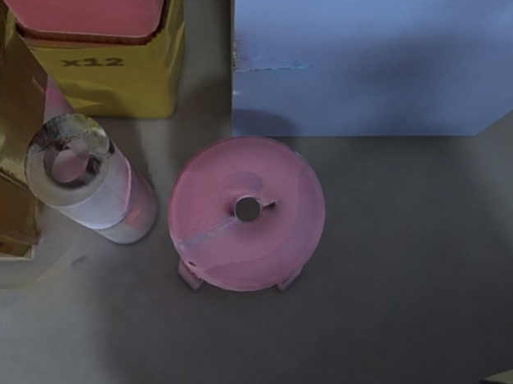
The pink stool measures 22 cm across.
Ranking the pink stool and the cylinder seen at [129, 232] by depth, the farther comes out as the cylinder.
